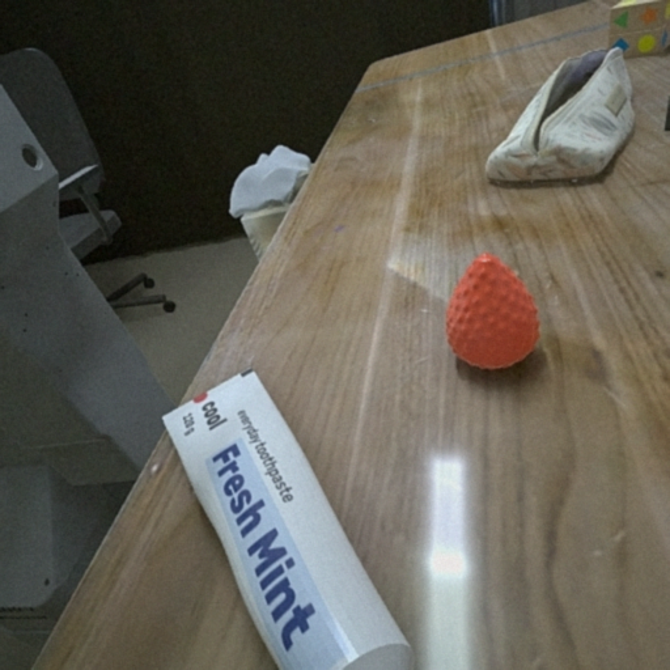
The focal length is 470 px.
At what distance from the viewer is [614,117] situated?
1.145 feet

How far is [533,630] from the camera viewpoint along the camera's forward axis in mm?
136

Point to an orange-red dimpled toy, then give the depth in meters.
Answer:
(480,302), 0.193 meters

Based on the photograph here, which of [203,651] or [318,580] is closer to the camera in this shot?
[318,580]

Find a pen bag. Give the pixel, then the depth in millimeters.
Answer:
(555, 128), 331 millimeters

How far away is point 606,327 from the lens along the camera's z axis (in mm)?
218

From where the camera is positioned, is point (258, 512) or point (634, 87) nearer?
point (258, 512)

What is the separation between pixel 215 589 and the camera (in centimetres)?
17.2

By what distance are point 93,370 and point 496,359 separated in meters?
0.683

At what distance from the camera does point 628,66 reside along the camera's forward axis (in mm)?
488

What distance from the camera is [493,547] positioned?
156 millimetres

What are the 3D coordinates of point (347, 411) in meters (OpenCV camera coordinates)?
(0.006, 0.036, 0.222)

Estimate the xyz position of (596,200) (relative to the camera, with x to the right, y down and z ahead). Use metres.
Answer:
(0.171, -0.088, 0.304)

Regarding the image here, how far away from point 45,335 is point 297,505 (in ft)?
2.039

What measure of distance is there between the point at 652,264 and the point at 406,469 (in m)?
0.172

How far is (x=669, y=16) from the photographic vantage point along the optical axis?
478 millimetres

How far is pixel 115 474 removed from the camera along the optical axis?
0.794 metres

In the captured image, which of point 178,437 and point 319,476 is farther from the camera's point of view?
point 178,437

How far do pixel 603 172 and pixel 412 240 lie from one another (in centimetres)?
14.4
